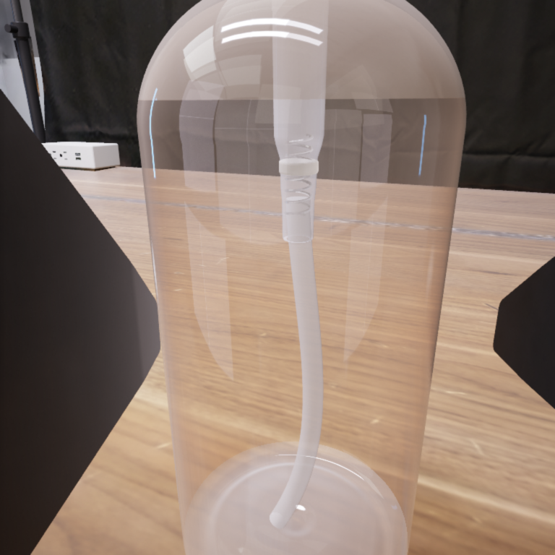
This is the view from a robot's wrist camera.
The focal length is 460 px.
In the wrist camera's image, what's the vertical gap between the point at (521, 504) and the gripper's pointing direction? Roughly is fine.
That's 8 centimeters down, gripper frame.
In the tool frame, what's the up/down move from the current aim to the point at (169, 450)? Roughly is fine.
Roughly 8 centimeters down.
how far left right up down to get on the point at (106, 450)
Roughly is fine.
Just 8 centimeters left and 8 centimeters down.
Before grasping the point at (169, 450), does the gripper need to go left? (yes/no)
yes
